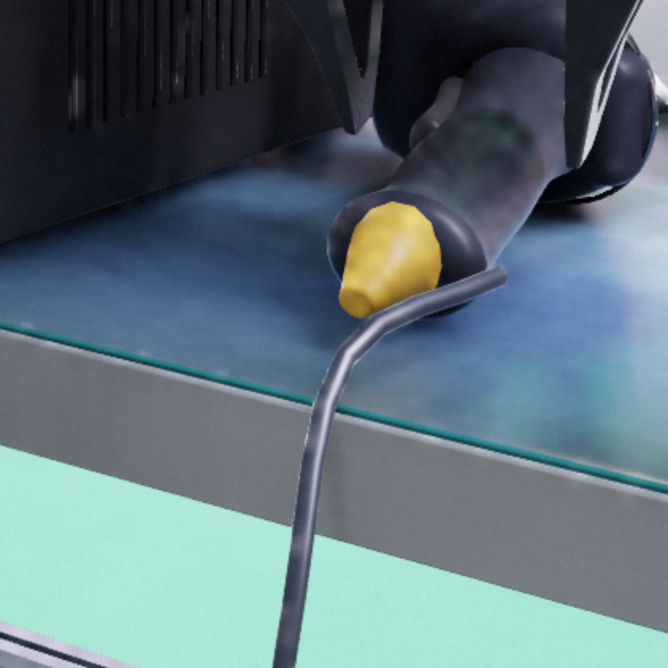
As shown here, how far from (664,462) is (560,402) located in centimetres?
4.1

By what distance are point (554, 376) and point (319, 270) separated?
0.100m

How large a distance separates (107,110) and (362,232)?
0.390ft

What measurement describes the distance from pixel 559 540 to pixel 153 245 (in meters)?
0.191

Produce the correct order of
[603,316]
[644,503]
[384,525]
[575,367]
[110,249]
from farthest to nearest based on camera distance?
[110,249] > [603,316] > [575,367] > [384,525] > [644,503]

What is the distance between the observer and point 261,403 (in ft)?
1.748

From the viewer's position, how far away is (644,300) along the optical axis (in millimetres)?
610

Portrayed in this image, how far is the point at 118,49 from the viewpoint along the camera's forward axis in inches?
25.74

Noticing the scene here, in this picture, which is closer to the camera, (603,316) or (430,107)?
(603,316)

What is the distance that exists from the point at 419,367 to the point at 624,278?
3.91 inches

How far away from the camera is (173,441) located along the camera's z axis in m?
0.550

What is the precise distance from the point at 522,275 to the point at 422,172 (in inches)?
2.00

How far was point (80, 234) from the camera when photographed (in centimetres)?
65.4

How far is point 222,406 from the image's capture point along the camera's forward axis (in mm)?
539

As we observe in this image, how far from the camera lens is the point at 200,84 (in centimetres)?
69.2

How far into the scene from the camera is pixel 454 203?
578 millimetres

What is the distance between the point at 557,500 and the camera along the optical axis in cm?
49.6

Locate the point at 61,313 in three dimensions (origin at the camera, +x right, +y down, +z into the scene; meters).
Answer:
(-0.070, -0.005, 0.583)

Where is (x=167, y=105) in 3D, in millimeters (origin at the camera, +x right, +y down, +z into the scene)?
(-50, -68, 680)

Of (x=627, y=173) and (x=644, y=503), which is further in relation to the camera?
(x=627, y=173)

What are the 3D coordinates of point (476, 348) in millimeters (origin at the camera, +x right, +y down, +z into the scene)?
(35, 4, 568)

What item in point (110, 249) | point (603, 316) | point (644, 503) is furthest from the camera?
point (110, 249)

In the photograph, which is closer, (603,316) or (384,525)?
(384,525)
